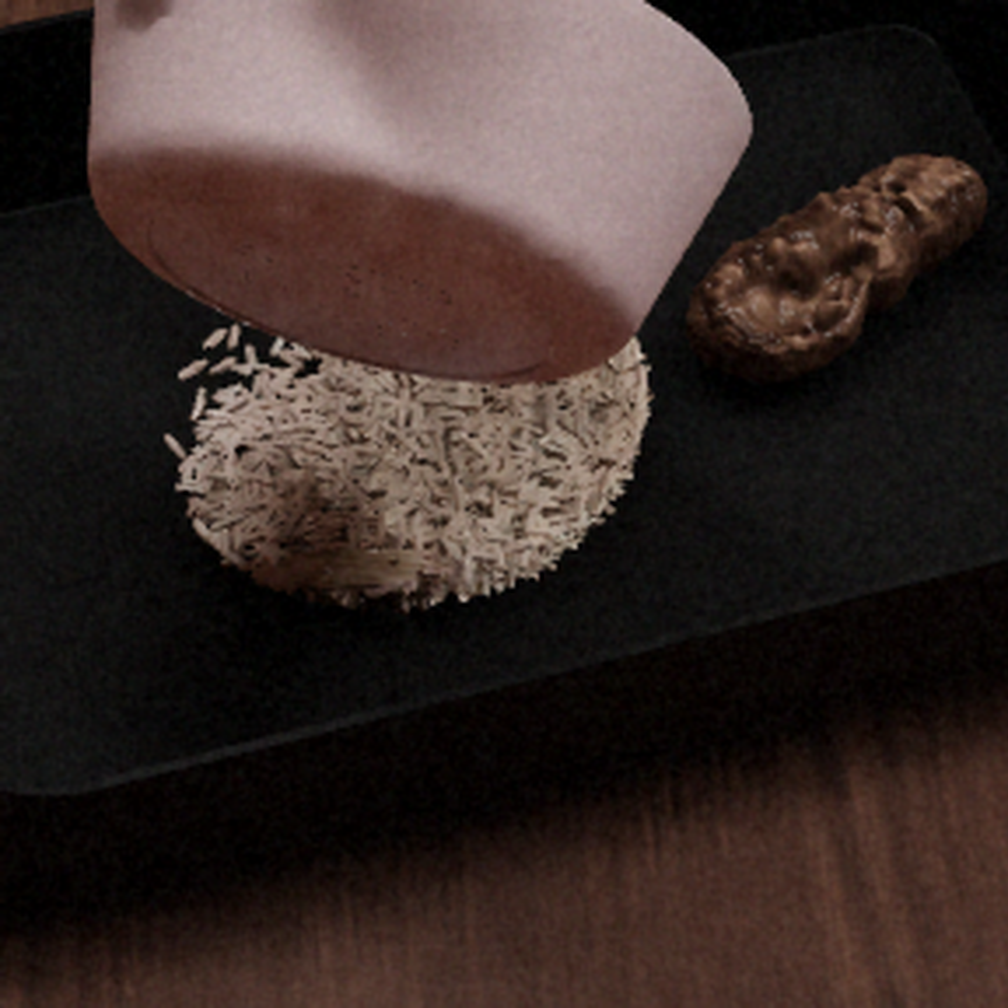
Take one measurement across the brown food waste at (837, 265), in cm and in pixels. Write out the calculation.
True span ~ 2.5 cm
Edge pixels: (805, 209), (866, 314)
Span in pixels = sqrt((866 - 805)**2 + (314 - 209)**2) = 121 px
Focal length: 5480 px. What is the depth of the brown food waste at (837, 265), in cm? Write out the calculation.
Depth = focal length * true span / span in pixels = 5480 * 2.5 / 121 = 113.2 cm
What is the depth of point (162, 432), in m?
1.065
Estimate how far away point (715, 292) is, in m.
1.079
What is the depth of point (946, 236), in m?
1.100
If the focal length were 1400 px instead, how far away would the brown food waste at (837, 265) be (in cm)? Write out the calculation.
Depth = focal length * true span / span in pixels = 1400 * 2.5 / 121 = 28.9 cm
